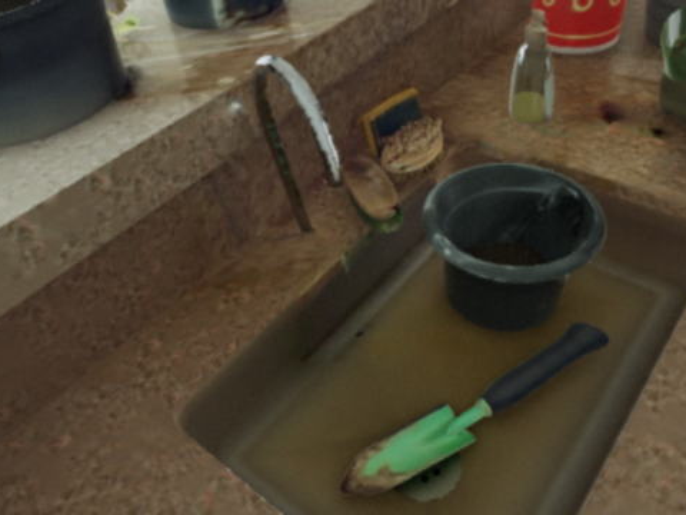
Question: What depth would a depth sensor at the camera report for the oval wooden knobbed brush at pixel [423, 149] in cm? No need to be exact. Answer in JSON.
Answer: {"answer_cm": 78}

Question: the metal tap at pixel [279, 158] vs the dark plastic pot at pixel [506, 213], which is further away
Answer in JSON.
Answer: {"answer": "dark plastic pot"}

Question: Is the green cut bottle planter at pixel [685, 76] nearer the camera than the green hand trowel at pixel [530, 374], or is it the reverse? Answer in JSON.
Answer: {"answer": "green hand trowel"}

